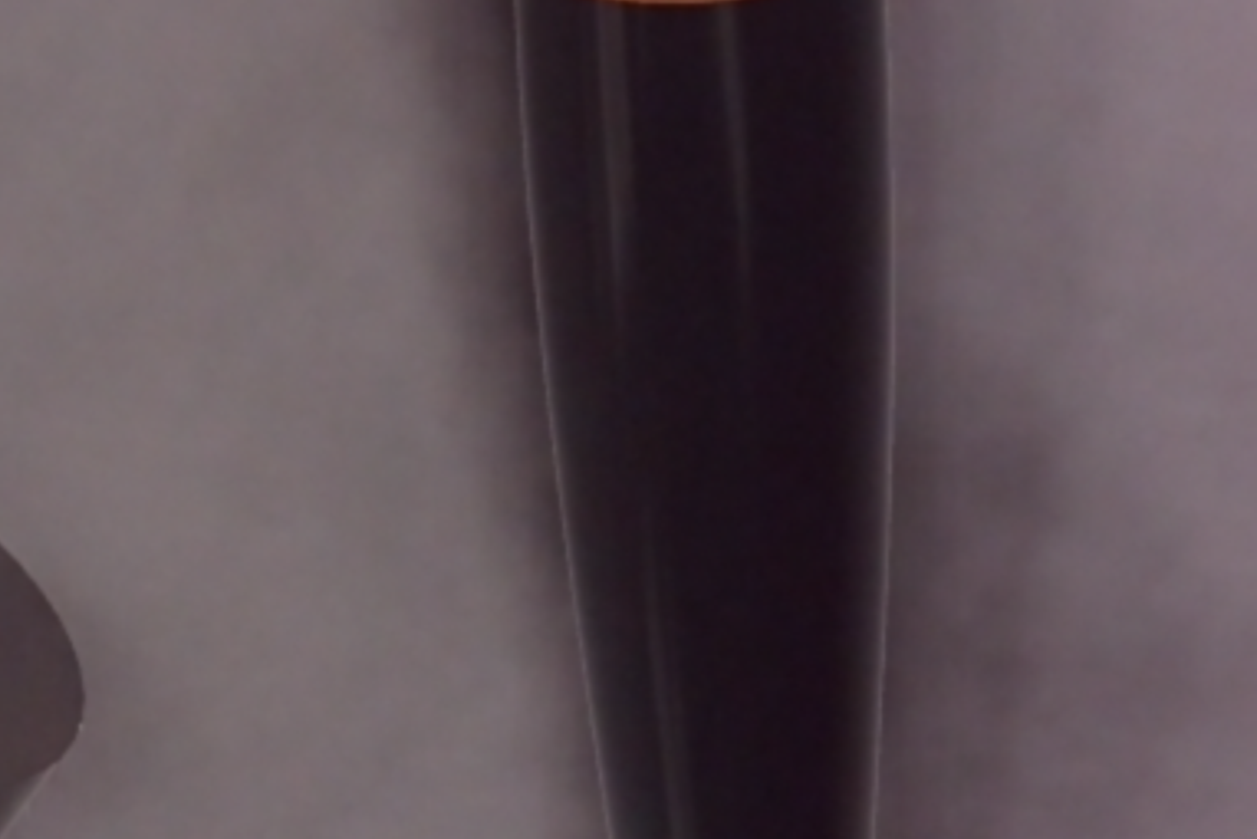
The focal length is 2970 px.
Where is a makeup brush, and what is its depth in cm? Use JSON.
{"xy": [712, 662], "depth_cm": 10.9}
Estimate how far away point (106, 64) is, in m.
0.106
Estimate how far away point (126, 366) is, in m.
0.114
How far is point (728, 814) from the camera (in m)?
0.114
